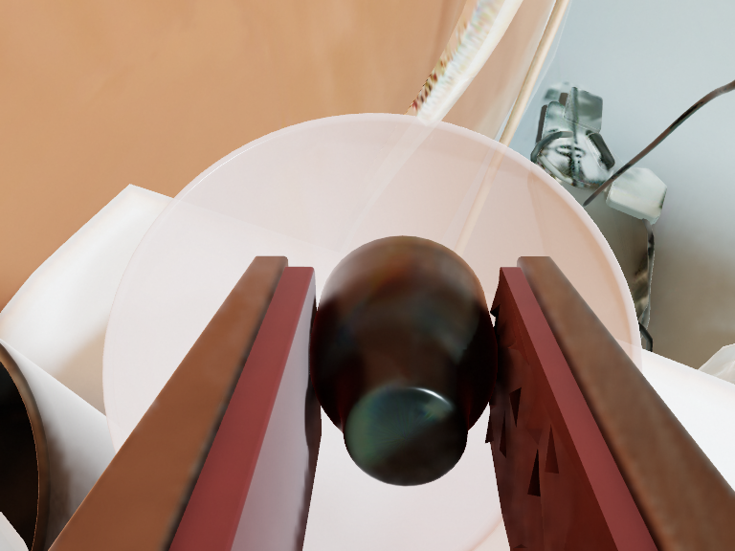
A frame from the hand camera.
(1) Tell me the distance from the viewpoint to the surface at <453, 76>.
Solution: 84 millimetres
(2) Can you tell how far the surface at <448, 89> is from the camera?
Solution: 88 millimetres
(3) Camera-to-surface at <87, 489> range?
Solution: 93 millimetres
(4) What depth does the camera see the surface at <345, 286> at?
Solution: 66 millimetres
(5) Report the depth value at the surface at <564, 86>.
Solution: 1045 millimetres
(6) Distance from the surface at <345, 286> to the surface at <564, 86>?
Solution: 1065 millimetres
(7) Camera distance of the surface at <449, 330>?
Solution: 61 millimetres
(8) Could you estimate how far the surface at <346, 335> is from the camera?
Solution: 62 millimetres
